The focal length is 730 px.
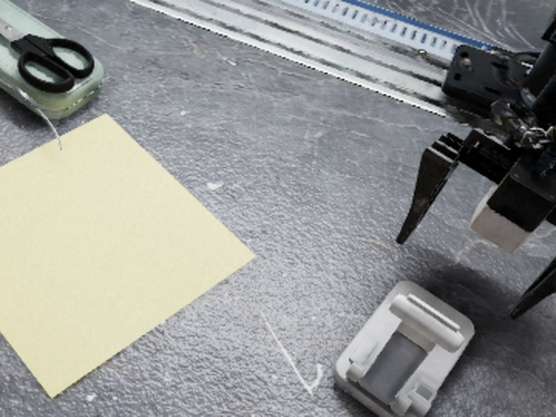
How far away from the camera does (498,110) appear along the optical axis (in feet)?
1.615

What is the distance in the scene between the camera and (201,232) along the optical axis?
1.957ft

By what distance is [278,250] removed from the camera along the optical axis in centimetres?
60.4

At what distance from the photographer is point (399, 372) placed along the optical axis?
49.6 centimetres

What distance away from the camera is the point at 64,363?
1.633 feet

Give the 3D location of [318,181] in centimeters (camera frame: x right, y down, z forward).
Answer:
(3.2, -2.4, 66.1)

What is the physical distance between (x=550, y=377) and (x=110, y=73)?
0.455 m

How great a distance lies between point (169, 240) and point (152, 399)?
136 mm

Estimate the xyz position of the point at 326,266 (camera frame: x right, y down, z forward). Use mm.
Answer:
(35, 46, 605)

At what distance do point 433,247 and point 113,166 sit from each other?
0.911 ft

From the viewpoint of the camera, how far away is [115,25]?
74.0 centimetres

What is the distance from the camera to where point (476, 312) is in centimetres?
60.9

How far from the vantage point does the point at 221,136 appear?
0.671 m

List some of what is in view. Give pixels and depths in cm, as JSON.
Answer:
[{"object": "black scissors", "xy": [33, 45], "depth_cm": 63.9}]
